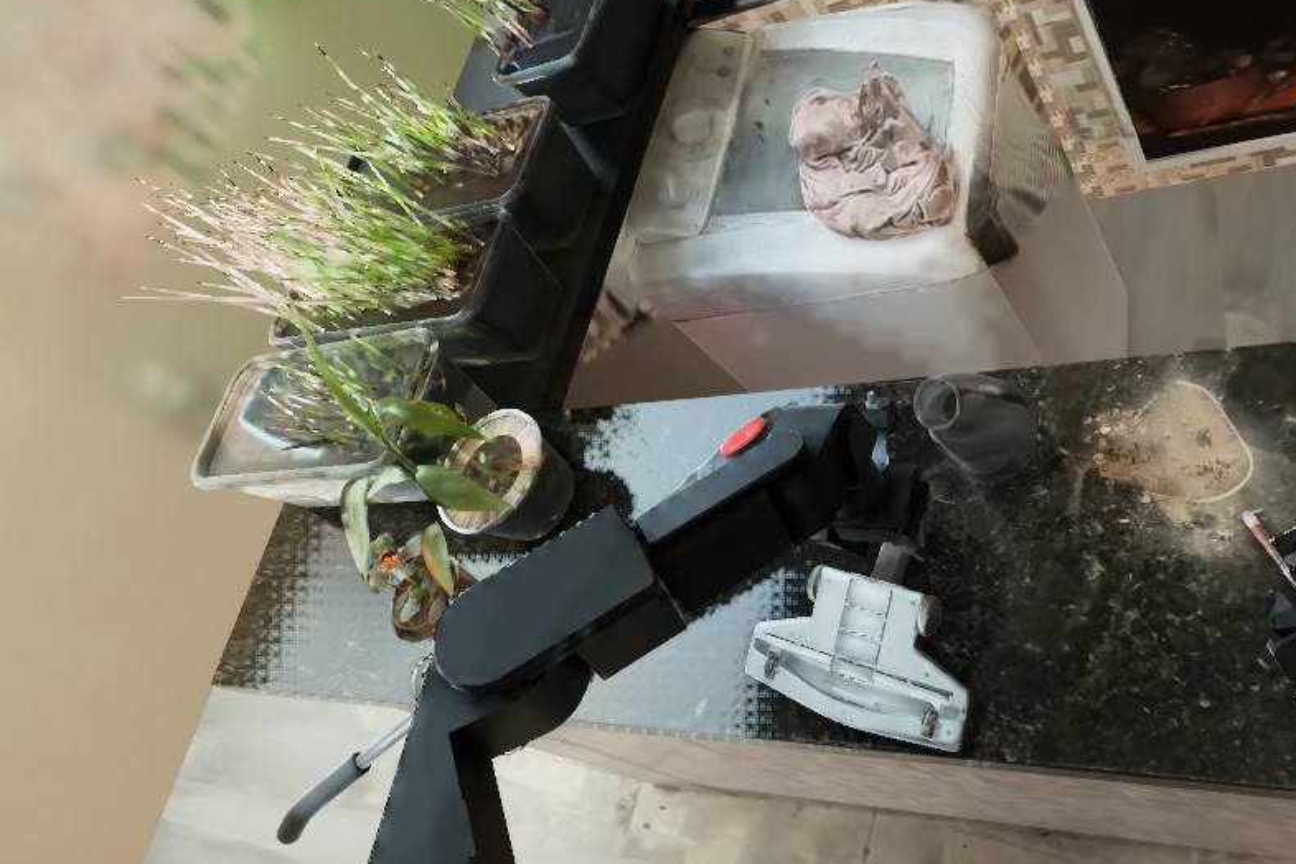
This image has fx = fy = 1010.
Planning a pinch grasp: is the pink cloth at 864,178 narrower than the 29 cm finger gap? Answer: Yes.
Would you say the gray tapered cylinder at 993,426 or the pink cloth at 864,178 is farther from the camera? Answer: The pink cloth.
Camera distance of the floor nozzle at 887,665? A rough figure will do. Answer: 91 cm.
